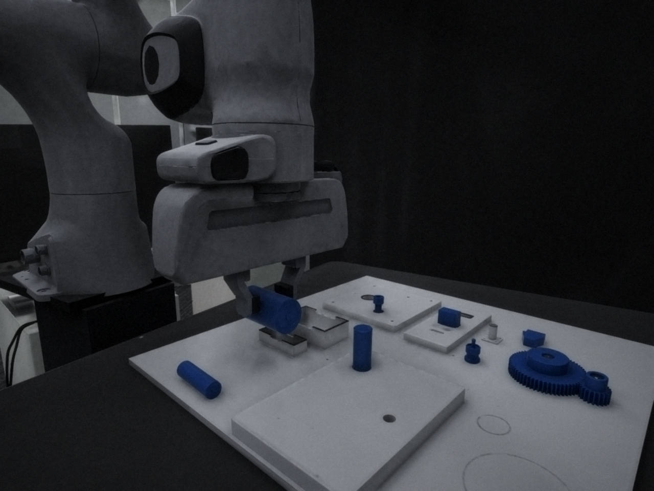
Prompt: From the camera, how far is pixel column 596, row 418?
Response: 12.3 in

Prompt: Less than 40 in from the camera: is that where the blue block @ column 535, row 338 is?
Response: yes

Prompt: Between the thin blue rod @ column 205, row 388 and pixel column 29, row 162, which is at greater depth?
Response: pixel column 29, row 162

